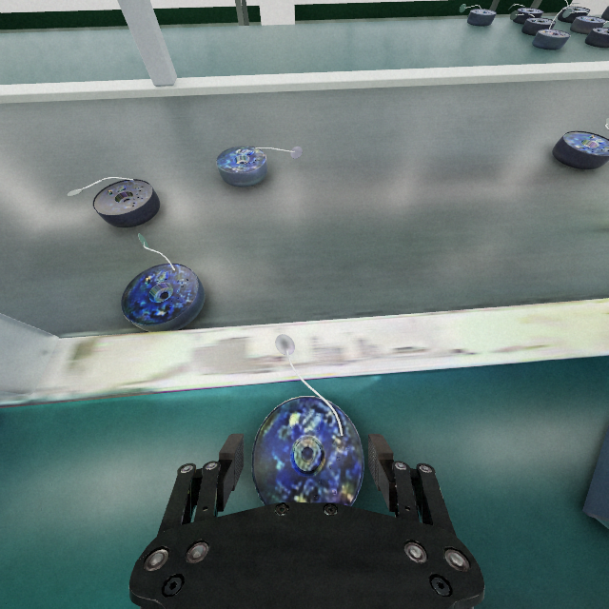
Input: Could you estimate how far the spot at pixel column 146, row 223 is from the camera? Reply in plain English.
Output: Close to 0.277 meters.
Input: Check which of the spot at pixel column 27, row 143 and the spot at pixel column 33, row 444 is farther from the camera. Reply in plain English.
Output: The spot at pixel column 27, row 143 is more distant.
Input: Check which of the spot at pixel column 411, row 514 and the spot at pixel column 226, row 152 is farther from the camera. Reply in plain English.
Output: The spot at pixel column 226, row 152, it's more distant.
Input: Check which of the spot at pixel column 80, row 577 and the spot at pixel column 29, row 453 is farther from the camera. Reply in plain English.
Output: My answer is the spot at pixel column 29, row 453.
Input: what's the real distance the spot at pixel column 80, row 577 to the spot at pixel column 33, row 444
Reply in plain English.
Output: Looks like 0.086 meters.
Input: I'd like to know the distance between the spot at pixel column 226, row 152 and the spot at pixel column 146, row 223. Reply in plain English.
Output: Approximately 0.141 meters.
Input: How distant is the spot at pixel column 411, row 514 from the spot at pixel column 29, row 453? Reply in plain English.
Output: I'd say 0.231 meters.
